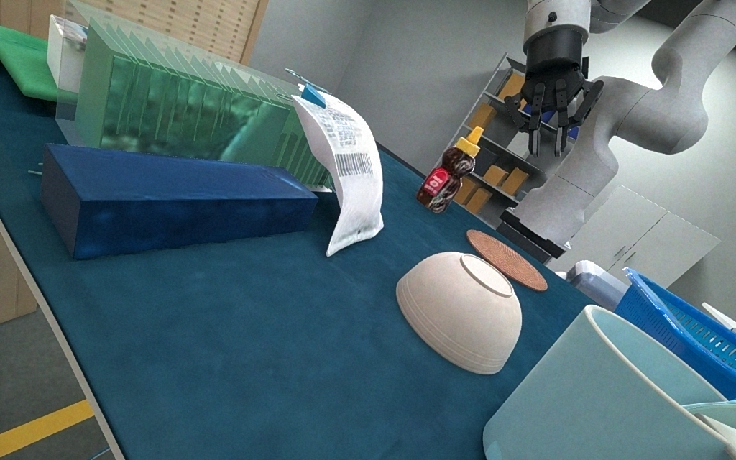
the white packet @ (358,218) vs the dark blue box @ (146,236) farther - The white packet.
sensor-to-beige bowl @ (480,333) distance - 24.4 centimeters.
measured distance pixel (218,340) to the white packet @ (358,218) - 17.3 centimeters.
